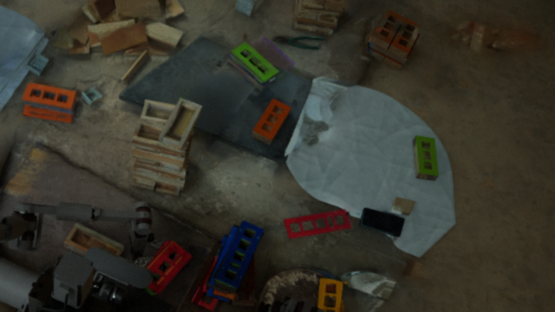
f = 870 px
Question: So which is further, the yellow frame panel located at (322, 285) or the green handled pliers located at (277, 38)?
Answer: green handled pliers

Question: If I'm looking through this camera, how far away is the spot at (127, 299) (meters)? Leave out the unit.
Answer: 2.05

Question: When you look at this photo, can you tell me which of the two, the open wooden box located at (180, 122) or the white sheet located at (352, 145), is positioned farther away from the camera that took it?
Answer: white sheet

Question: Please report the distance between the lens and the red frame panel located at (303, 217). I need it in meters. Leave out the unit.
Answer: 3.24

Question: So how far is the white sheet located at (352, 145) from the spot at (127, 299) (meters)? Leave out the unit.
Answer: 1.59

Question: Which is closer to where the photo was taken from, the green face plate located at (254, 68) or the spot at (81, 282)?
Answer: spot at (81, 282)

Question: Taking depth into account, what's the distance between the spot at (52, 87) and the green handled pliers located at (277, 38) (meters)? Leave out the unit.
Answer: 0.97

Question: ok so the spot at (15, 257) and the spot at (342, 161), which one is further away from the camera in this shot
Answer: spot at (342, 161)

